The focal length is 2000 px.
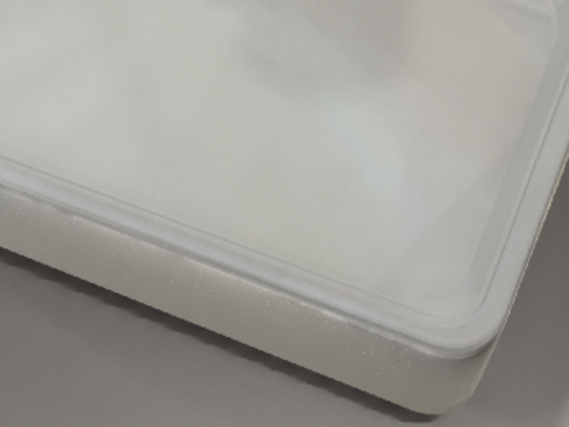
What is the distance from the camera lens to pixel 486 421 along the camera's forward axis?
0.769 m

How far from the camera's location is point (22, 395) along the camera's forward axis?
2.516ft

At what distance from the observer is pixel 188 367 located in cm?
77.2

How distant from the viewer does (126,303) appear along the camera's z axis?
779 mm

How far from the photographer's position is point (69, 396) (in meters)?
0.767

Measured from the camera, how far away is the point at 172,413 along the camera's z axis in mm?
766

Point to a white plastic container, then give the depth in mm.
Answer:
(339, 20), 708 mm
